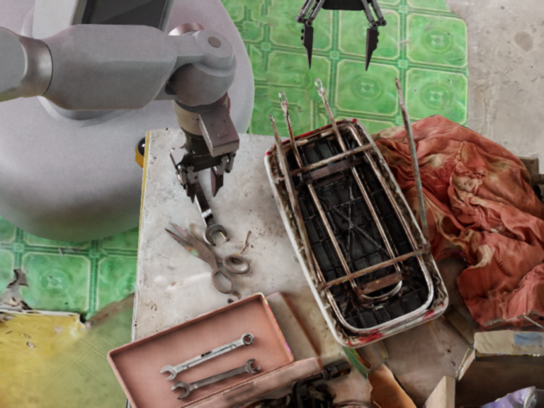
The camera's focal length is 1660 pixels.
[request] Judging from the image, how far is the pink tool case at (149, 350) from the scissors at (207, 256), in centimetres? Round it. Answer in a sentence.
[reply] It comes to 17 cm.
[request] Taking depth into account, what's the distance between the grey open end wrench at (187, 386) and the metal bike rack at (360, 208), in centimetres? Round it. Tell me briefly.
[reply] 37 cm or so.
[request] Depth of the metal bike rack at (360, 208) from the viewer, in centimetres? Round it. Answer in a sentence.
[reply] Its depth is about 243 cm.
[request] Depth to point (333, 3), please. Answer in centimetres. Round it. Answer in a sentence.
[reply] That's 231 cm.
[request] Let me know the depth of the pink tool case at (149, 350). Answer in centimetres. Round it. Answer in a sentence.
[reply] It's roughly 236 cm from the lens.
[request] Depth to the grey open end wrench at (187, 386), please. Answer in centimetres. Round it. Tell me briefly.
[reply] Depth: 233 cm.
